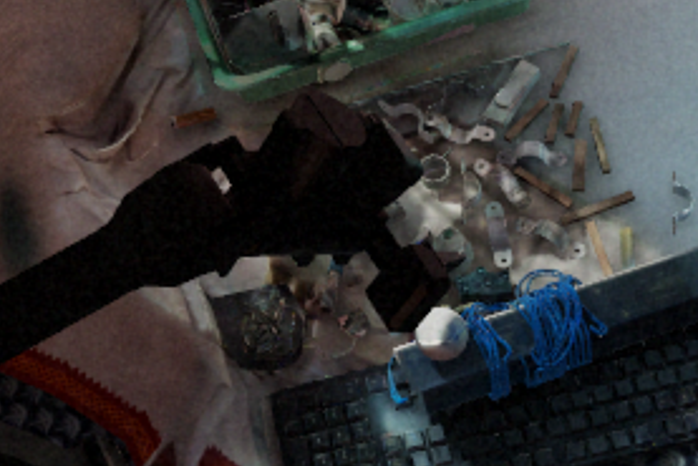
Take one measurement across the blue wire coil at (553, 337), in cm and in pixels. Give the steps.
Real size ≈ 7.8 cm
Edge pixels: (524, 295), (574, 367)
Size in the image = √((574 − 524)² + (367 − 295)²) = 88 px
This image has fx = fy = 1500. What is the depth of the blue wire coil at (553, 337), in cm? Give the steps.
Distance = focal length × real size / size in the image = 1500 × 7.8 / 88 = 133.0 cm
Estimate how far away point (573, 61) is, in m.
1.626
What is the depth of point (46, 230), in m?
1.497
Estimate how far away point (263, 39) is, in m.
1.626
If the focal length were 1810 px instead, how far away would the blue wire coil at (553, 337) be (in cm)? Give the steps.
Distance = focal length × real size / size in the image = 1810 × 7.8 / 88 = 160.4 cm
